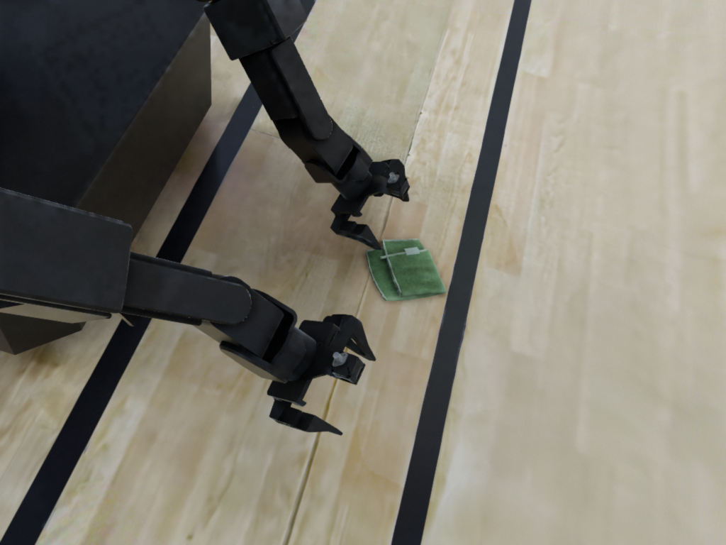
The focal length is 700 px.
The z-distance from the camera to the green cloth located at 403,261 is 1163 millimetres.
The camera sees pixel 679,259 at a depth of 1280 millimetres.
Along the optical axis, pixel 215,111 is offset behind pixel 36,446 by 381 millimetres.
